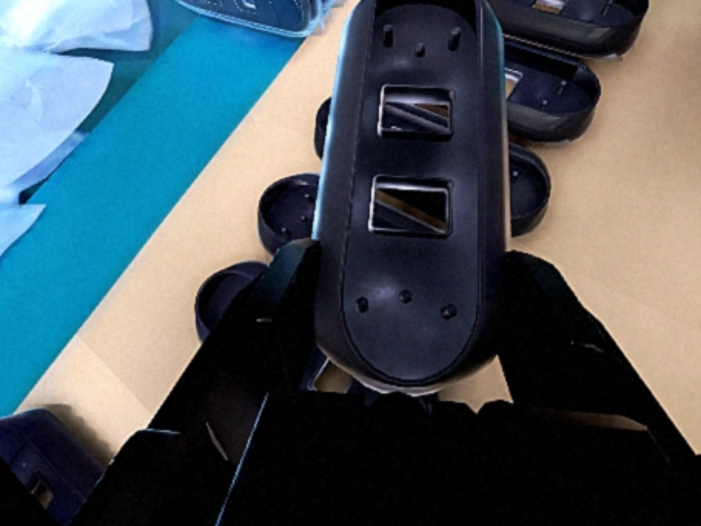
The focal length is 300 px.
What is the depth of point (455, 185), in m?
0.105
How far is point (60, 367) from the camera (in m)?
0.200
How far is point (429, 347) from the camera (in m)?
0.091
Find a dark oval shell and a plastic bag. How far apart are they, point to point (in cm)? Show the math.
Dark oval shell: pixel (560, 87), depth ≈ 18.2 cm
Plastic bag: pixel (25, 116), depth ≈ 25.1 cm
Gap across the image ≈ 40.0 cm
Depth gap = 25.1 - 18.2 = 6.9 cm
Total distance = √(gap across the image² + depth gap²) = √(40.0² + 6.9²) = 40.6 cm
